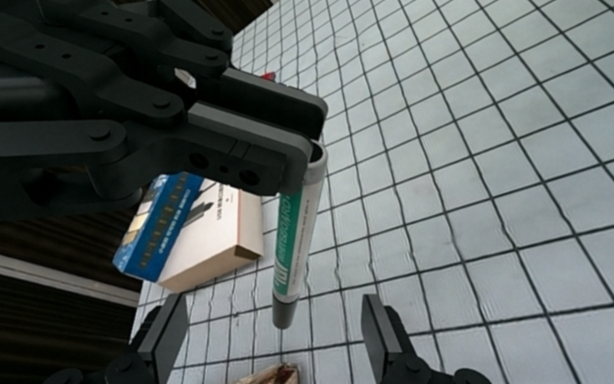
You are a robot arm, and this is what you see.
Q: Say whether the marker at pixel (292, 248) sits closer to the lens than the blue long box at pixel (160, 201) does.
1. Yes
2. No
A: 1
Q: At what distance from the camera does point (379, 335) appear?
1. 13.7 cm
2. 7.5 cm
A: 1
Q: Depth check: which is nearer the camera, point (220, 299) or the cylinder at pixel (285, 320)?
1. point (220, 299)
2. the cylinder at pixel (285, 320)
A: 2
